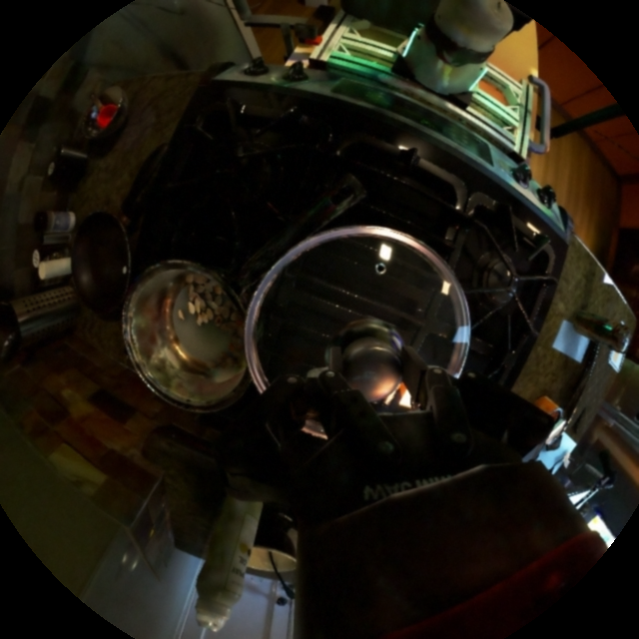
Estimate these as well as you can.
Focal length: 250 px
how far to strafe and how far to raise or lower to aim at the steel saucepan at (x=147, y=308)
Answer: Approximately 263 mm to the left and 12 mm up.
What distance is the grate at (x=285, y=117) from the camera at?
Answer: It's roughly 265 mm from the lens.
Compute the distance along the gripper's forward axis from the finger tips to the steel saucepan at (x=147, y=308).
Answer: That'd be 115 mm.
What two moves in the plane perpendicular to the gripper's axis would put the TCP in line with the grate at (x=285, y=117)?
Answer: The in-plane displacement from the gripper axis to the grate at (x=285, y=117) amounts to 83 mm to the left and 264 mm up.
